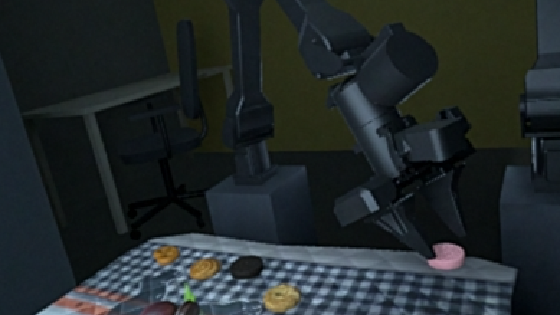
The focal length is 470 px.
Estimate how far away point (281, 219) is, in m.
0.831
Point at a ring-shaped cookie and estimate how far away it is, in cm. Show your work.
Pixel: (282, 297)
Edges: (263, 297), (300, 297)
Size in the image = 300 − 263 = 37 px
True size ≈ 3.9 cm
Distance = focal length × true size ÷ size in the image = 470 × 3.9 ÷ 37 = 49.5 cm
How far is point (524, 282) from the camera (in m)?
0.640
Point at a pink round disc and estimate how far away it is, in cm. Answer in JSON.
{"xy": [446, 261], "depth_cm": 49.0}
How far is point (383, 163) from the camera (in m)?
0.500
